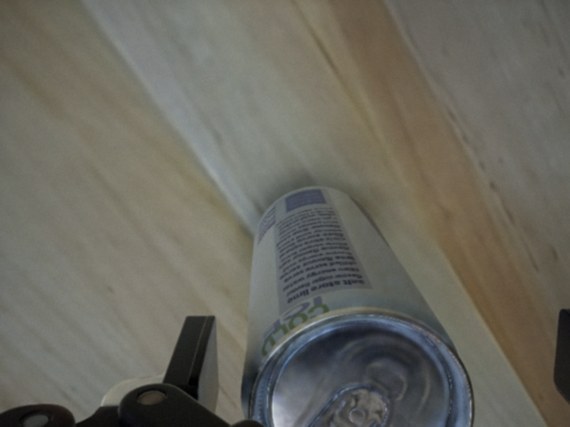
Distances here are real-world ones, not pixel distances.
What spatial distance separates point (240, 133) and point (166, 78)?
0.119 feet

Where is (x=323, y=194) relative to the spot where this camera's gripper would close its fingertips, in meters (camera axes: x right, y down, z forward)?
(-0.013, -0.038, 0.070)

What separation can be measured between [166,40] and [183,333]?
134 millimetres

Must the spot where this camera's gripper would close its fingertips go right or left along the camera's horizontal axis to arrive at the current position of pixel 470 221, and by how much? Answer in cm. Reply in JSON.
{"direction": "right", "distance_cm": 6.1}

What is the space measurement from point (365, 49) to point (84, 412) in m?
0.191

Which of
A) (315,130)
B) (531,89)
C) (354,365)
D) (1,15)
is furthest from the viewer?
(531,89)

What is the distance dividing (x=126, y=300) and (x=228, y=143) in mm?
76

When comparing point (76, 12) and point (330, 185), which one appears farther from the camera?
point (330, 185)

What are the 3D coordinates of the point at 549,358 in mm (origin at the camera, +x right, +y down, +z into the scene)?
(140, 77, 334)

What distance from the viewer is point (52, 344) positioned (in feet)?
0.816

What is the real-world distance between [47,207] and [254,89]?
92 millimetres

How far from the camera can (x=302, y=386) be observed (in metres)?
0.138

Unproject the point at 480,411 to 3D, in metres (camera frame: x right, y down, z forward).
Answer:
(0.102, 0.103, 0.327)

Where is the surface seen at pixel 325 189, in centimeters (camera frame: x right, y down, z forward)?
(1.6, -1.0, 25.0)

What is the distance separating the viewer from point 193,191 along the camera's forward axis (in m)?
0.253

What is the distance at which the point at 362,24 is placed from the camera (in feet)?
0.854

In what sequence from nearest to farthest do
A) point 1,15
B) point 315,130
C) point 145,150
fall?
point 1,15 → point 145,150 → point 315,130

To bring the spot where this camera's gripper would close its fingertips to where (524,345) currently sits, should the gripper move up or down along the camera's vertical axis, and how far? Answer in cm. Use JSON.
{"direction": "down", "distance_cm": 3.8}

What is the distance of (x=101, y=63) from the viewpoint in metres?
0.232

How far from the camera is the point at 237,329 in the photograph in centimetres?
27.3

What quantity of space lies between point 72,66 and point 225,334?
4.94 inches

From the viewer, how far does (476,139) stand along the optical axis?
0.952 feet

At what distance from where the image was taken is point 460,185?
293mm

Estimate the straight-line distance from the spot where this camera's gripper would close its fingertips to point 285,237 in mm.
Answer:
45

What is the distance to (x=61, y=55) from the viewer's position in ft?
0.745
